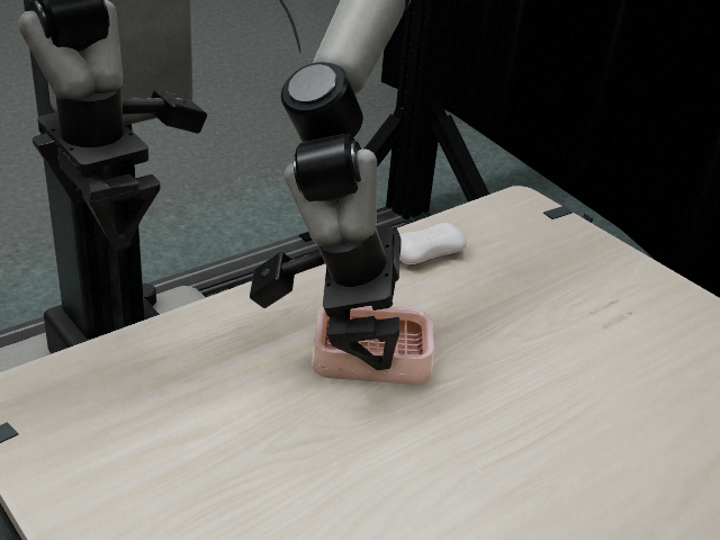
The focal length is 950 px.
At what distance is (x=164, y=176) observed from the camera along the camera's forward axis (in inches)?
99.59

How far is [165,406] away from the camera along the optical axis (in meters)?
0.909

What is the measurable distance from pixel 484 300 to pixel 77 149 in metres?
0.487

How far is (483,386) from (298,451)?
21.0 cm

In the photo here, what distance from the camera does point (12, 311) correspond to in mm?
2008

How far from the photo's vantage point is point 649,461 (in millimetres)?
894

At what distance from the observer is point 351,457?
871 millimetres

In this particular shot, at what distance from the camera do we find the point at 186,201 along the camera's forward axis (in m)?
2.427

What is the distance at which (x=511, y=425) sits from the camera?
92.1 cm

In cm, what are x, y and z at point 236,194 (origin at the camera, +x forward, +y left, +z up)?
(247.8, 32.1, 19.8)

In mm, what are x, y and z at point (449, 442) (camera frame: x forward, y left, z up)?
(896, -84, -163)

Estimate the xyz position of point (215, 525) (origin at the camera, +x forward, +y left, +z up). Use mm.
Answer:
(795, 121, -214)

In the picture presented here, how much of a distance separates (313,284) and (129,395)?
0.870 feet

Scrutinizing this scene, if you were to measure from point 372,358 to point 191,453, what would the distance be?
0.646 feet

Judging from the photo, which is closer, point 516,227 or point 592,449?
point 592,449

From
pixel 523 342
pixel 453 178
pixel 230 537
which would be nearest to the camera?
pixel 230 537

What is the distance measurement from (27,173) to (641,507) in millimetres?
2043

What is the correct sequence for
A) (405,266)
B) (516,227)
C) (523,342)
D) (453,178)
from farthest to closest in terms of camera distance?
(453,178)
(516,227)
(405,266)
(523,342)

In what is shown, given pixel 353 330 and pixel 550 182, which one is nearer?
pixel 353 330

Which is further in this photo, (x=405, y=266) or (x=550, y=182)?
(x=550, y=182)

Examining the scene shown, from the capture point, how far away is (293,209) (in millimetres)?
2432

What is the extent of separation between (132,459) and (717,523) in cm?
52.1

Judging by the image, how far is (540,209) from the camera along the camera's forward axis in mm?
1272
